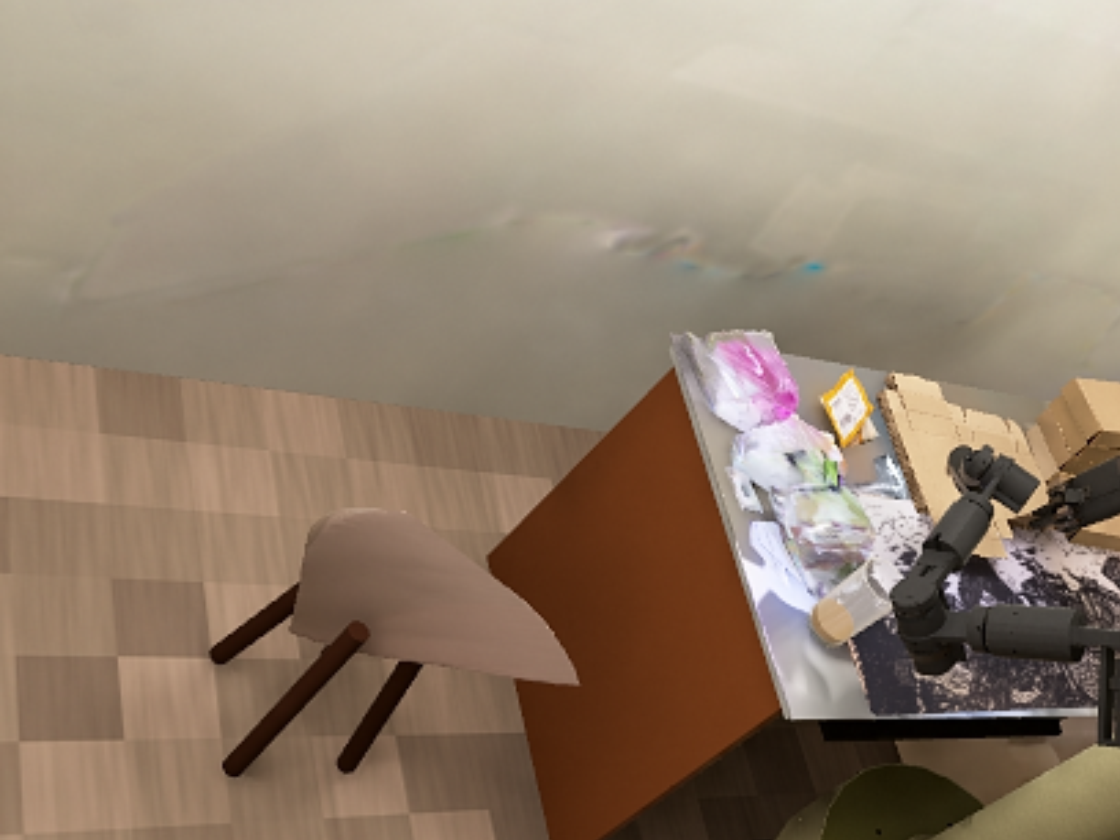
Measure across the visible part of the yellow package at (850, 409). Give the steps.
True size ≈ 10.4 cm
Opposite edges: (839, 382), (861, 435)
Size in the image = sqrt((861 - 839)^2 + (435 - 382)^2) = 57 px
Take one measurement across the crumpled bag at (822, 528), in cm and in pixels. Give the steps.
True size ≈ 14.4 cm
Opposite edges: (786, 549), (861, 506)
Size in the image = sqrt((861 - 786)^2 + (549 - 506)^2) = 86 px
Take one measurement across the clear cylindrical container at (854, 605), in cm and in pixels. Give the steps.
True size ≈ 16.4 cm
Opposite edges: (815, 638), (897, 571)
Size in the image = sqrt((897 - 815)^2 + (638 - 571)^2) = 106 px
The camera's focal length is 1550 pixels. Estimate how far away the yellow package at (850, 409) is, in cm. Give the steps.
Distance = focal length * true size / size in the image = 1550 * 10.4 / 57 = 282.8 cm
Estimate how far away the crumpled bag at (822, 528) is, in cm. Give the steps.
Distance = focal length * true size / size in the image = 1550 * 14.4 / 86 = 259.5 cm
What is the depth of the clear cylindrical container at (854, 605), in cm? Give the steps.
Distance = focal length * true size / size in the image = 1550 * 16.4 / 106 = 239.8 cm
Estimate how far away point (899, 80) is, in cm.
273.2
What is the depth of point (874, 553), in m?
2.600
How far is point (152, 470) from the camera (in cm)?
273.8
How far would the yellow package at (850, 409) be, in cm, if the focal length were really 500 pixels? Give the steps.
Distance = focal length * true size / size in the image = 500 * 10.4 / 57 = 91.2 cm
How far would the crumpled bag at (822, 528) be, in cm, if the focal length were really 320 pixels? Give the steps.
Distance = focal length * true size / size in the image = 320 * 14.4 / 86 = 53.6 cm
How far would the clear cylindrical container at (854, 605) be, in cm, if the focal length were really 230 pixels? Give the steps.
Distance = focal length * true size / size in the image = 230 * 16.4 / 106 = 35.6 cm
